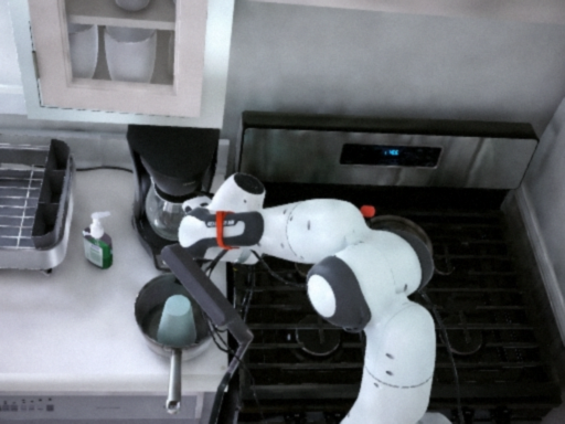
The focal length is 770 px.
Taking the dish rack at pixel 38,261 as the closer one, how much farther is the spot at pixel 102,160? In metres, please. Answer in JSON.
=> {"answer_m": 0.30}
Taking the spot at pixel 103,103 as the closer one, how much farther is the stove grate at pixel 288,390? In metres, please. Answer in JSON.
=> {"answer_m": 0.23}
Taking the spot at pixel 59,220 as the closer one, how much farther is the spot at pixel 483,200? In metres, please. Answer in JSON.
=> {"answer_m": 0.32}
Estimate, in the real 3D scene, the distance from the dish rack at pixel 38,261 to the stove grate at pixel 288,390. In metres, please. Answer in JSON.
=> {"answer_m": 0.63}
Find the depth of the spot at pixel 350,144. In metres, please. Answer in JSON.
=> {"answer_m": 1.88}
